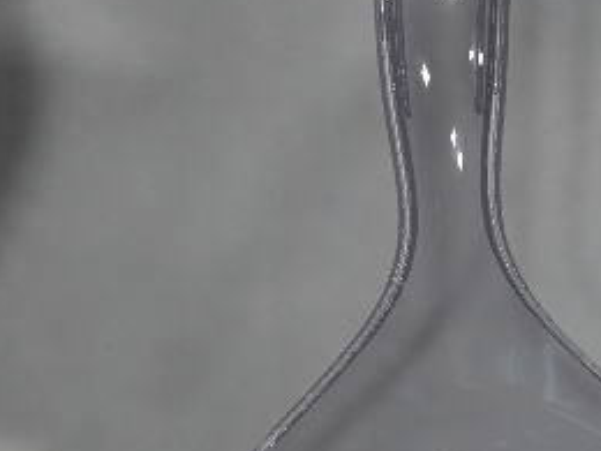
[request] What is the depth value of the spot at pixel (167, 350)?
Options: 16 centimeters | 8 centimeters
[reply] 16 centimeters
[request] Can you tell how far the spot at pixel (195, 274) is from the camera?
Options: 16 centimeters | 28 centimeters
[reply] 16 centimeters
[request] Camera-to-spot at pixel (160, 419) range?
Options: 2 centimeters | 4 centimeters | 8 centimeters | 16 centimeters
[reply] 16 centimeters
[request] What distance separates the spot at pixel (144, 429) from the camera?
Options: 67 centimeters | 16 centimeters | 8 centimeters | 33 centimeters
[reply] 16 centimeters
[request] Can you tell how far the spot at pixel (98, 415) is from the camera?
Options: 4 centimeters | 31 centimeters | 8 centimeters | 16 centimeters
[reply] 16 centimeters
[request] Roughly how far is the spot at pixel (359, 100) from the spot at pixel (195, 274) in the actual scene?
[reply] 3 centimeters
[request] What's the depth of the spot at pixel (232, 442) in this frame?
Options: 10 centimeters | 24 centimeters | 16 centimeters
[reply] 16 centimeters
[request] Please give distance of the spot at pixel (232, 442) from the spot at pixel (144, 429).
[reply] 1 centimeter
